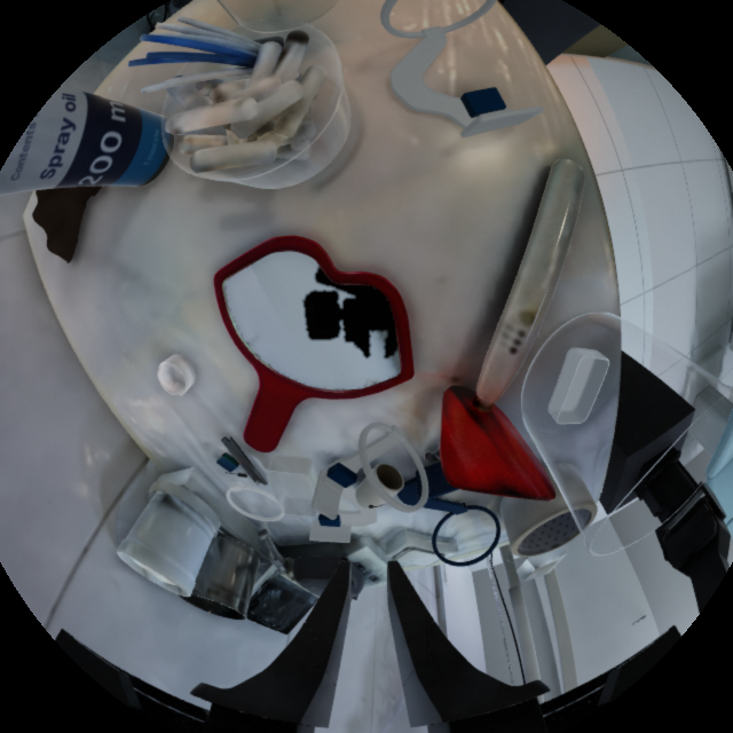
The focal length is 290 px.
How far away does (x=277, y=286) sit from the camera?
0.15 meters

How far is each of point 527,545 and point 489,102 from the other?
1.149 feet

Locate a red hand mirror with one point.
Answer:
(322, 355)

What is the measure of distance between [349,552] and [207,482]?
163 mm

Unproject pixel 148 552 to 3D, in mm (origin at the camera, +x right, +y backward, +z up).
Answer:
(-178, -149, -152)

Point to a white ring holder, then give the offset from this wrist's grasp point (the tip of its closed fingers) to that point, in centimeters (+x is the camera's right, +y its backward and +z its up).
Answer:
[325,485], offset (-3.3, -11.0, -0.9)

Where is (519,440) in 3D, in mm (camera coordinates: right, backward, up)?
(87, -144, -42)

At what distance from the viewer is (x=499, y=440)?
0.454ft

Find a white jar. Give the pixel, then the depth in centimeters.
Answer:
[168, 525], 18.2 centimeters

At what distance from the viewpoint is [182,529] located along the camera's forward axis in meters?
0.19

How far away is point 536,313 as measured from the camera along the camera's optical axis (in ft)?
0.41

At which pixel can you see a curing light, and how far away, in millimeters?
(475, 426), 143 millimeters

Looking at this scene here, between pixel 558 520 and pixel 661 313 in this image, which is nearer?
pixel 558 520

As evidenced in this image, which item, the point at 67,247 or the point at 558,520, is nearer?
the point at 67,247

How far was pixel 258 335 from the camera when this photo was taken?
0.546 ft

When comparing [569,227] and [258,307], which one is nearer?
[569,227]

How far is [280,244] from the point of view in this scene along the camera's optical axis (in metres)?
0.14

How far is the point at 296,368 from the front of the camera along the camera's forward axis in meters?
0.18

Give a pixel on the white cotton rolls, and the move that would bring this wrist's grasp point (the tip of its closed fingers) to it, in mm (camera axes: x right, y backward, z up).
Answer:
(250,113), offset (-41, 34, 169)

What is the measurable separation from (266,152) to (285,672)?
15.9 cm

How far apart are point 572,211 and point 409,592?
0.18 metres

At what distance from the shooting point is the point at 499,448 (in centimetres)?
13.2
